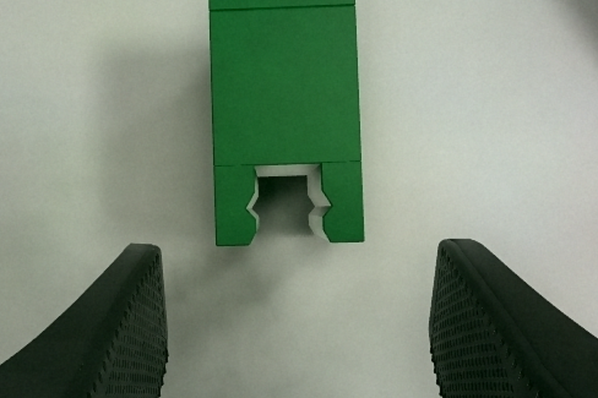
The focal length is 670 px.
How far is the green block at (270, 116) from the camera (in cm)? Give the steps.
Real span ≈ 2.8 cm
Endpoints: (212, 118), (360, 113)
Apparent span = sqrt((360 - 212)^2 + (118 - 113)^2) = 148 px
Depth = focal length * real span / apparent span = 670 * 2.8 / 148 = 12.7 cm
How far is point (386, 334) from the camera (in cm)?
16.9
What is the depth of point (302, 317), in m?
0.17
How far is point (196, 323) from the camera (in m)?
0.17
